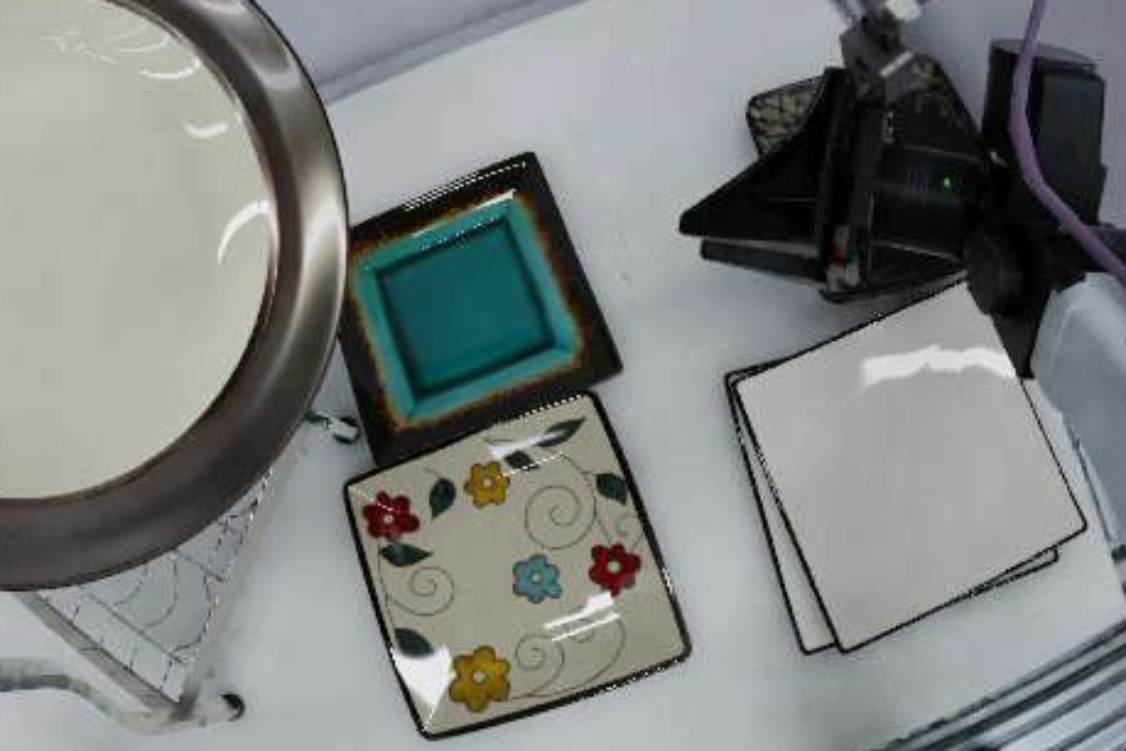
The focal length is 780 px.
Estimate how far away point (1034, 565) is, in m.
0.475
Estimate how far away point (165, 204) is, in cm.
25.5
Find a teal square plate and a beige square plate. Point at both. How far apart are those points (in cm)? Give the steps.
Teal square plate: pixel (494, 258), depth ~ 63.6 cm
Beige square plate: pixel (506, 536), depth ~ 56.8 cm
Offset across the image ~ 21.4 cm
Depth offset = 63.6 - 56.8 = 6.8 cm
Total distance = sqrt(offset across the image**2 + depth offset**2) = sqrt(21.4**2 + 6.8**2) = 22.5 cm
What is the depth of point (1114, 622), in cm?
46.7
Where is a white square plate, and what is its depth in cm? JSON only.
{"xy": [940, 450], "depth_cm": 51.6}
